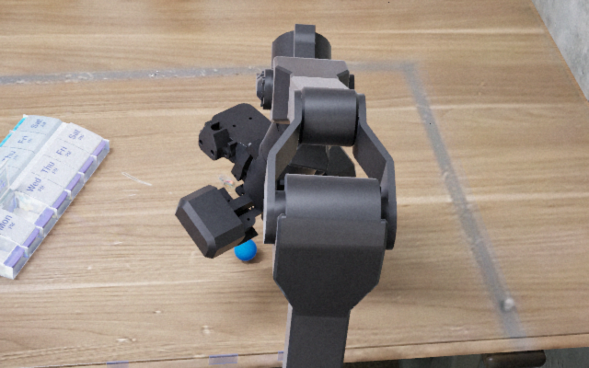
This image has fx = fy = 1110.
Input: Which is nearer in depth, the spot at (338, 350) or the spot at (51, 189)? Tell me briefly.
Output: Closer: the spot at (338, 350)
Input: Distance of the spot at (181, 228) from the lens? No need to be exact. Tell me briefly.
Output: Estimated at 1.2 metres.
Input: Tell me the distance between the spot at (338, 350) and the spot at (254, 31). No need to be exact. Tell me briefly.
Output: About 0.8 metres apart.
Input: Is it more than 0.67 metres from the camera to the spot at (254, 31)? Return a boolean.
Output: True
